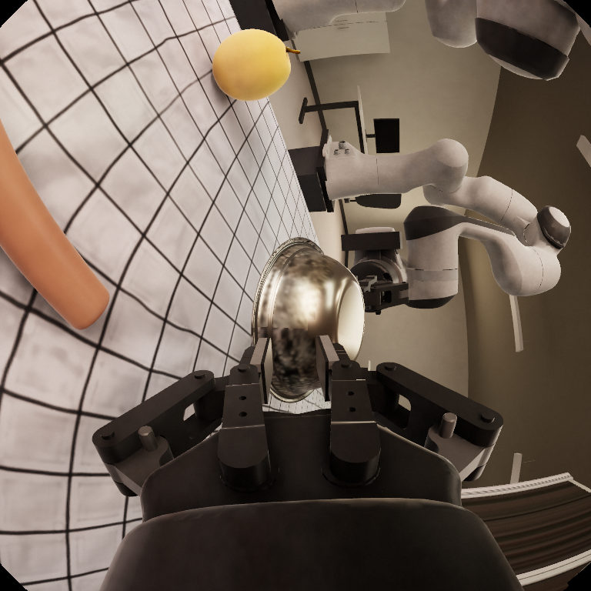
In this photo, does the surface at x=74, y=358 lie less than 26 centimetres from the point the shot was taken from?
Yes
In this photo, does the surface at x=251, y=38 lie less than 7 centimetres from the point the shot was taken from?
No
In this photo, does the wooden stick seen at x=46, y=272 lie less than 16 centimetres from the point the shot was taken from?
Yes
